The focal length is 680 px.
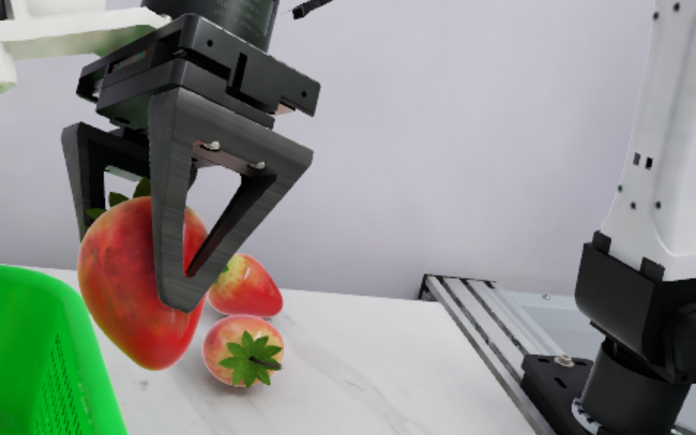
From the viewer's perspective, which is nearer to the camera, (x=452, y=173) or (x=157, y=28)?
(x=157, y=28)

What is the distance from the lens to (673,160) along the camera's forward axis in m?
0.429

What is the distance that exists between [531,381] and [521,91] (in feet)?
1.058

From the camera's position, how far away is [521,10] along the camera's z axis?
0.735 meters

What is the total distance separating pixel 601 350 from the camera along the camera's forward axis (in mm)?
517

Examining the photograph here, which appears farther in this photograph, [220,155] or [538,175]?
[538,175]

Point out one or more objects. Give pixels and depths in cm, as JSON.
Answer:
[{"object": "red fake fruit", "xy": [142, 334], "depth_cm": 23.9}, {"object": "green plastic basket", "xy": [32, 359], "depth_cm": 39.8}]

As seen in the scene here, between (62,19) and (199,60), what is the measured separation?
4.9 centimetres

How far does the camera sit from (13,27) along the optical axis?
22.0cm

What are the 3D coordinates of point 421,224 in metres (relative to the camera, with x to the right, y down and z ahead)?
(0.082, 0.010, 0.793)

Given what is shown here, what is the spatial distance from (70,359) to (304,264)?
17.91 inches

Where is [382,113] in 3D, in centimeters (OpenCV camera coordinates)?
(3.4, -10.9, 74.0)

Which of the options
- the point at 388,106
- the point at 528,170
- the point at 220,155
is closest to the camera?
the point at 220,155

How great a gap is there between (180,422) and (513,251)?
0.496 metres

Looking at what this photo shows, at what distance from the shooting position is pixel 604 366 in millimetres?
509

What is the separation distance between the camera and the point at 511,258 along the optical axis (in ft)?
2.732

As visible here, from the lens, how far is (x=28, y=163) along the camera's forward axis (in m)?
0.675

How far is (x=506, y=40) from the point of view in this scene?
742mm
